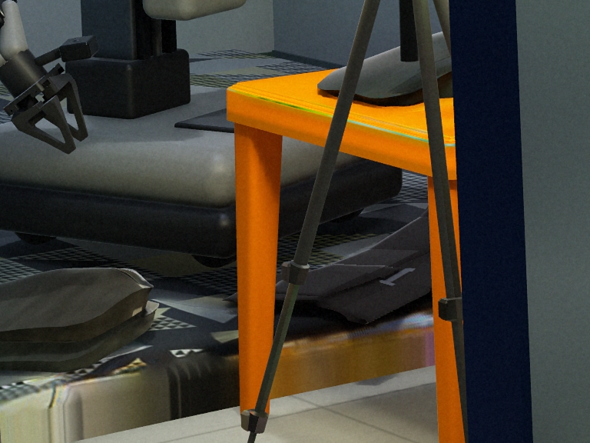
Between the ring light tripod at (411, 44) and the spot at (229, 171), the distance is 1.12 meters.
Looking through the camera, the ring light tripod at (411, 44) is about 3.18 meters away.
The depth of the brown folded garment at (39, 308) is 3.96 meters.
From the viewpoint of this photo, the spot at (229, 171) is 4.27 meters away.
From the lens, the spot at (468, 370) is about 2.57 meters away.
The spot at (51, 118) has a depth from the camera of 4.06 meters.
